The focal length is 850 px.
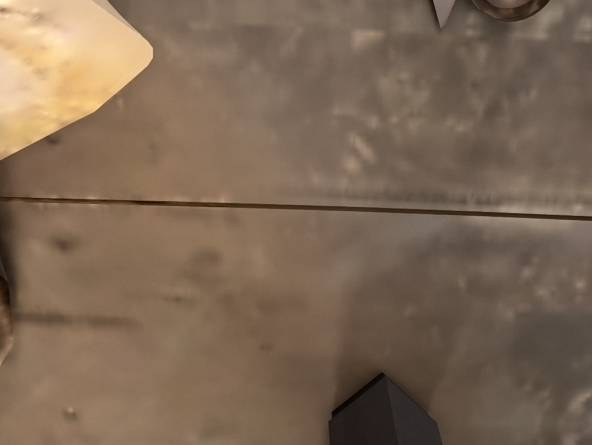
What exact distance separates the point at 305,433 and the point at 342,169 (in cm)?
19.2

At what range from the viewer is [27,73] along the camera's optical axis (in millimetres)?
388

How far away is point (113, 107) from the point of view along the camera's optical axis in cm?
48.9

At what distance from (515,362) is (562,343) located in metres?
0.033

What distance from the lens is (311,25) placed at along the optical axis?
47.1 centimetres

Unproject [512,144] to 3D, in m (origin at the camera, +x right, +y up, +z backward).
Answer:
(0.126, 0.046, -0.499)

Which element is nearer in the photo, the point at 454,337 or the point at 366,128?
the point at 366,128

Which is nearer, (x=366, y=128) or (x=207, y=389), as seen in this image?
(x=366, y=128)

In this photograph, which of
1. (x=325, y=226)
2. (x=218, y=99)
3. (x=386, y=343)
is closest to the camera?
(x=218, y=99)

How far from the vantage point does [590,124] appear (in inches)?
19.48

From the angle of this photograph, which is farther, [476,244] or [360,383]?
[360,383]

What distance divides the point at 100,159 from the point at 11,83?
0.114 meters

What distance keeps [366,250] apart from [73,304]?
0.189 m

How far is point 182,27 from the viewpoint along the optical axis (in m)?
0.471

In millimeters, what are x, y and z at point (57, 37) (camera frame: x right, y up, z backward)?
(-105, 82, -374)

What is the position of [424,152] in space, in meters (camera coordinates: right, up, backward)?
(0.076, 0.041, -0.501)

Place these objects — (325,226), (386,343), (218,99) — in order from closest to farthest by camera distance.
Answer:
(218,99)
(325,226)
(386,343)

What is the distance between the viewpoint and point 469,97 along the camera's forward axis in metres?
0.488

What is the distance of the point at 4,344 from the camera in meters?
0.515

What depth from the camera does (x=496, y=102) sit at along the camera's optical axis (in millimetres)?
489

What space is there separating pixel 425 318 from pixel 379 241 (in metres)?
0.062

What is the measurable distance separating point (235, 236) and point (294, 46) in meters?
0.122

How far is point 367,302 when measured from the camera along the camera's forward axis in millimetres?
541
